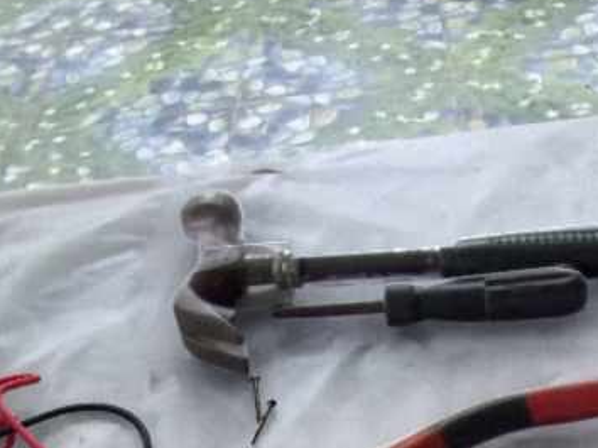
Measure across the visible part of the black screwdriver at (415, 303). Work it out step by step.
Physical size: about 13.9 cm
Edge pixels: (272, 314), (587, 290)
Apparent size = sqrt((587 - 272)^2 + (314 - 290)^2) = 316 px
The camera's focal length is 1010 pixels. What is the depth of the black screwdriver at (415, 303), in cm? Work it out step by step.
Distance from the camera = focal length * physical size / apparent size = 1010 * 13.9 / 316 = 44.4 cm
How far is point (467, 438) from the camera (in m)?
0.380
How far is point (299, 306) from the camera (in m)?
0.451
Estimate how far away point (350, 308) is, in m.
0.448
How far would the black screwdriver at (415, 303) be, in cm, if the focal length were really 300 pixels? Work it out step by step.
Distance from the camera = focal length * physical size / apparent size = 300 * 13.9 / 316 = 13.2 cm
